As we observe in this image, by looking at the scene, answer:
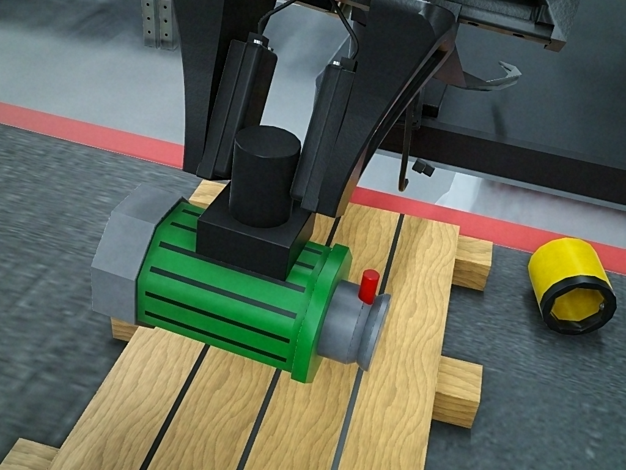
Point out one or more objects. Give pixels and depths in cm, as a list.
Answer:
- yellow cylinder (564,272): 41.7 cm
- motor (175,283): 25.5 cm

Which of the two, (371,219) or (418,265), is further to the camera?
(371,219)

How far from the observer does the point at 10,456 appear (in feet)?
1.016

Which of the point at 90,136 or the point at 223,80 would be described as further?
the point at 90,136

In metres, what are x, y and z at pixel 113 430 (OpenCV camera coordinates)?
(-0.089, 0.087, 0.317)

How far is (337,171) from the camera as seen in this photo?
232mm

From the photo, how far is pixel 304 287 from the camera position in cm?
24.9

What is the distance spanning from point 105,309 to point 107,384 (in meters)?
0.083

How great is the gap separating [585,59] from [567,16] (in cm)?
69.1

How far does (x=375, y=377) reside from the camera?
35.4cm

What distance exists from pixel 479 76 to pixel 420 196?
3.905 feet

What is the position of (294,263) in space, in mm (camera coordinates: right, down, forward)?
(-7, 10, 254)

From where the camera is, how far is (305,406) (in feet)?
1.103

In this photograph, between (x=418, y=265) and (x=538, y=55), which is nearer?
(x=418, y=265)

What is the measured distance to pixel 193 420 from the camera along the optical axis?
325 millimetres

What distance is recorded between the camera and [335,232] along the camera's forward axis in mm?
446

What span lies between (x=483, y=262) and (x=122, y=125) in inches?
72.86

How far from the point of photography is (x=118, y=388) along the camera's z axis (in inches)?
13.20
